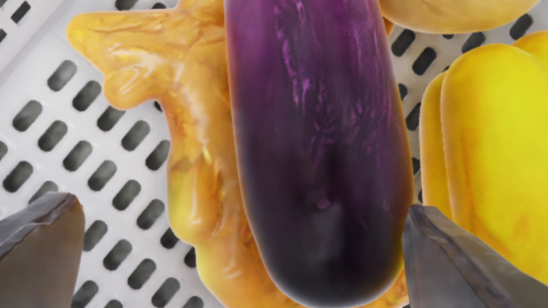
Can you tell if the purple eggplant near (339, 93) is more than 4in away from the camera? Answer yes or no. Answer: yes
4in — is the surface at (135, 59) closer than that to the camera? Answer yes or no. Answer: no
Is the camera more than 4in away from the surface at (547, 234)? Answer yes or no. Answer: yes
